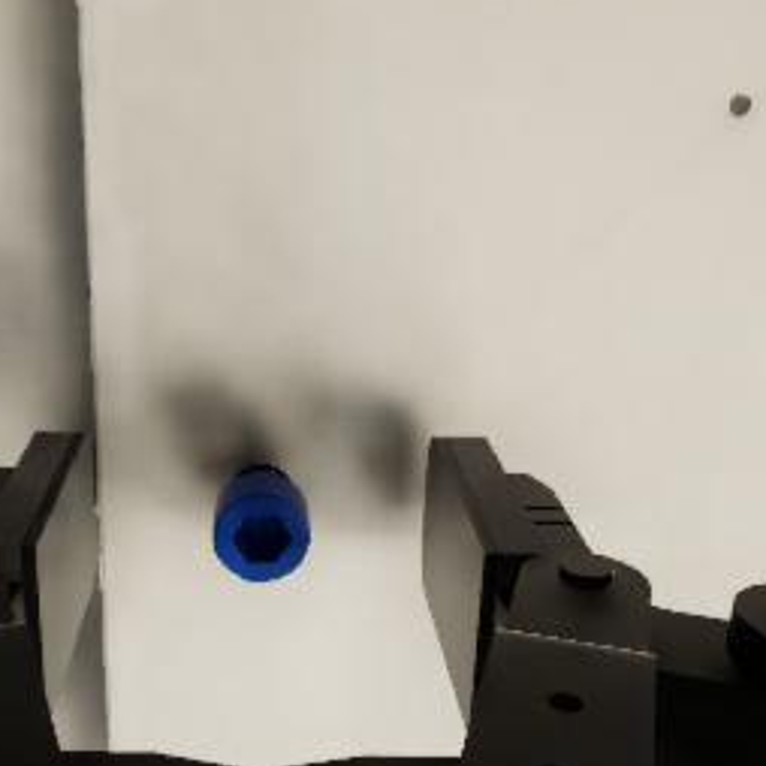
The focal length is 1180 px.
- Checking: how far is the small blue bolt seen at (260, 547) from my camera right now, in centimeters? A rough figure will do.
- 16 cm
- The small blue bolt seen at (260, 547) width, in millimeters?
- 12 mm
